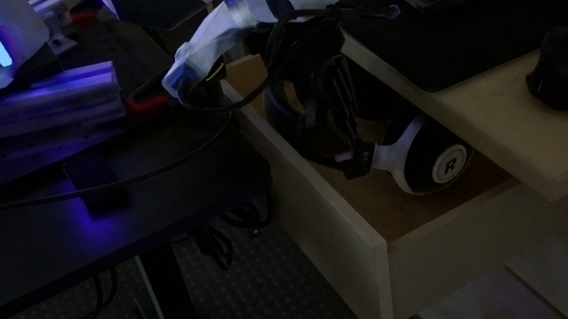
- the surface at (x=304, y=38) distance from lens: 50.4 cm
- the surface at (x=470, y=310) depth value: 108.3 cm
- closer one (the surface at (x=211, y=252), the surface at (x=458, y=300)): the surface at (x=211, y=252)
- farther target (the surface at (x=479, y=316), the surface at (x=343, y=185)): the surface at (x=479, y=316)
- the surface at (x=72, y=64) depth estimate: 79.2 cm
